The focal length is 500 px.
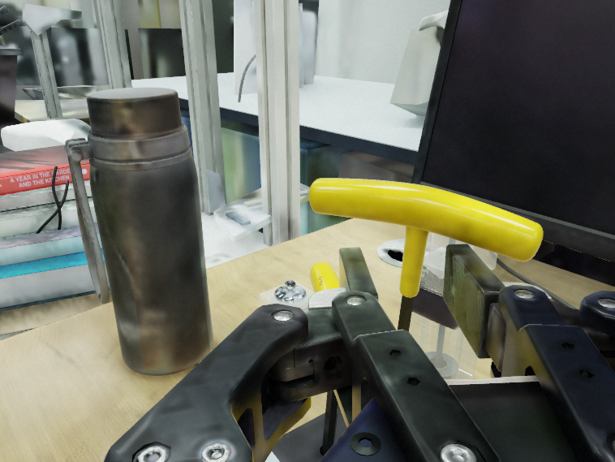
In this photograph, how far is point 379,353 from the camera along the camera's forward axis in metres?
0.10

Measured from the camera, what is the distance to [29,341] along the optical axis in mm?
481

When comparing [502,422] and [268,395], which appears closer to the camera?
[502,422]

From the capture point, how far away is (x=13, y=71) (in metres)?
1.14

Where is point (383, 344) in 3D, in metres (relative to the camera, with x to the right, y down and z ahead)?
(0.015, 0.023, 0.100)

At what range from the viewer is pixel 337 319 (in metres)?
0.12

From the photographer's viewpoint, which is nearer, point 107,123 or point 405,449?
point 405,449

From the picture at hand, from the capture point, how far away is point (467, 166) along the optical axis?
585mm

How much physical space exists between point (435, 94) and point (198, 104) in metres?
0.42

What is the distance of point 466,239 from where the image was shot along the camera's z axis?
168mm

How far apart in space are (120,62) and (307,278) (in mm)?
853

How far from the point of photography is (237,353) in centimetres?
10.6

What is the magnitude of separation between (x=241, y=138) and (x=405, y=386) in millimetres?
1298

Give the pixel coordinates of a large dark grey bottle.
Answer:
[164,226]

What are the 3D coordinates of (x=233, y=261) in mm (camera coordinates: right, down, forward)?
(-95, 39, 640)

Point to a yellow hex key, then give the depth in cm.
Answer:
[442,214], 16.7 cm

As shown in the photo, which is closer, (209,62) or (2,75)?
(209,62)

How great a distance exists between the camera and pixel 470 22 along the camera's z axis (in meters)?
0.57

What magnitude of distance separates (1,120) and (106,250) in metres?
0.97

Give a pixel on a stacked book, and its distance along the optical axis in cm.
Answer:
[6,221], 60.6 cm
